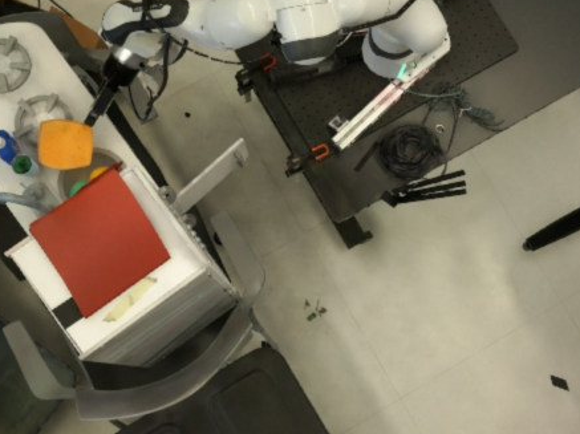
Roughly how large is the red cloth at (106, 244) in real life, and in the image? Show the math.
Physical span ≈ 21.3 cm
Endpoints: (74, 194), (132, 285)
Span in pixels = √((132 - 74)² + (285 - 194)²) = 108 px
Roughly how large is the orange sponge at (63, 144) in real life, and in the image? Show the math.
Physical span ≈ 11.9 cm
Endpoints: (37, 144), (92, 144)
Span in pixels = 92 - 37 = 55 px
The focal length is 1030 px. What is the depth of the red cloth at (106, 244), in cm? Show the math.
Distance = focal length · physical span / span in pixels = 1030 · 21.3 / 108 = 203.1 cm
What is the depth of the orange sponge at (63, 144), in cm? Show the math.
Distance = focal length · physical span / span in pixels = 1030 · 11.9 / 55 = 222.9 cm
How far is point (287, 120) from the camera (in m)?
2.601
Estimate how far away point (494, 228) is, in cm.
335.5
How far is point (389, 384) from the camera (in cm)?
324.3
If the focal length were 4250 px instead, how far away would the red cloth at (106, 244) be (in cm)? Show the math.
Distance = focal length · physical span / span in pixels = 4250 · 21.3 / 108 = 838.2 cm
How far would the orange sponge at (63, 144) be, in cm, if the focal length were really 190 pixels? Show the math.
Distance = focal length · physical span / span in pixels = 190 · 11.9 / 55 = 41.1 cm
